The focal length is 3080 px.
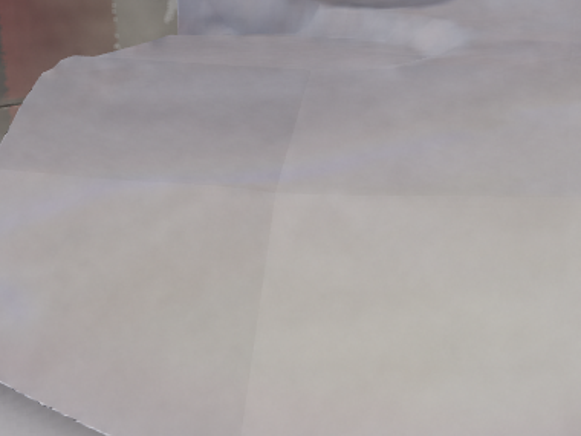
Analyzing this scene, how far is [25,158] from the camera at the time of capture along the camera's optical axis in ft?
1.166

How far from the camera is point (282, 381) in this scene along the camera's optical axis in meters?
0.326

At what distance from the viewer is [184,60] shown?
1.325ft

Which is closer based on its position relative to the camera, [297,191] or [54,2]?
[297,191]

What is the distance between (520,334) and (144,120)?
65mm

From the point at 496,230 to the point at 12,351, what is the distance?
56 millimetres

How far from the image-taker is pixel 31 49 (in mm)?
459

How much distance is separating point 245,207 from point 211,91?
0.134ft

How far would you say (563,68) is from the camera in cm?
39.0

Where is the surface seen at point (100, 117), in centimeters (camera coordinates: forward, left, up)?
(37.2, 2.3, 1.2)

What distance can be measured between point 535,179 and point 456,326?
1.14 inches

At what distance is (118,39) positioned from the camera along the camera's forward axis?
461mm

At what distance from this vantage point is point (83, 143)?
0.362m

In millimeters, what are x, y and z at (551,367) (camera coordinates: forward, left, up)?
(325, -28, -16)

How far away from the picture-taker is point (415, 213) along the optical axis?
34.6 centimetres

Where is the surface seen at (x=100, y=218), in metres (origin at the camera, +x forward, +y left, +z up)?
(0.345, 0.021, 0.000)

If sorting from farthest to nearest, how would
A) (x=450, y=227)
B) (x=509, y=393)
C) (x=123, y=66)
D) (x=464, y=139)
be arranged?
(x=123, y=66)
(x=464, y=139)
(x=450, y=227)
(x=509, y=393)

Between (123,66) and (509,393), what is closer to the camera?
(509,393)

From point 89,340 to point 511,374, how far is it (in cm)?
4.5

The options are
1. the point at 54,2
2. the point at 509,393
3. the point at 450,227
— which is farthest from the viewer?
the point at 54,2

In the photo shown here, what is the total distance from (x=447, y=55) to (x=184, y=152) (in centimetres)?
5.7

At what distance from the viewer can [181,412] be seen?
32.2cm

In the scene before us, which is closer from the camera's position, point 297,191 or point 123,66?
point 297,191
